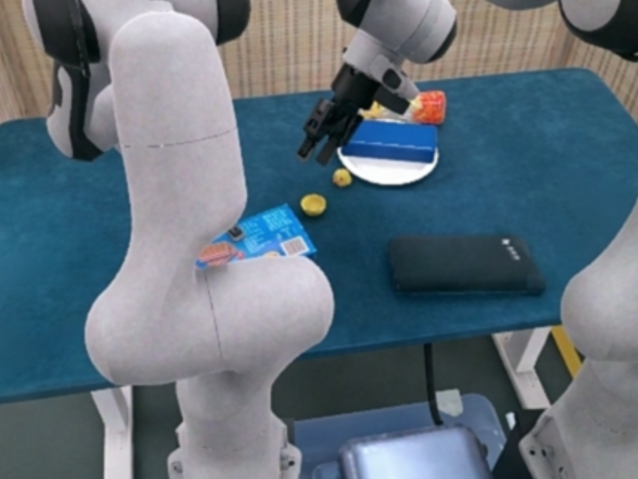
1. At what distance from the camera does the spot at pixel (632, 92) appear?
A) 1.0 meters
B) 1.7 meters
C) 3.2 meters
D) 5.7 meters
B) 1.7 meters
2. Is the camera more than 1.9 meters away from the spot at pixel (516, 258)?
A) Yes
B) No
B) No
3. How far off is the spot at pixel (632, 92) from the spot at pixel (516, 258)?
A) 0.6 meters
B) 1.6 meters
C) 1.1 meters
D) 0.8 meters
D) 0.8 meters
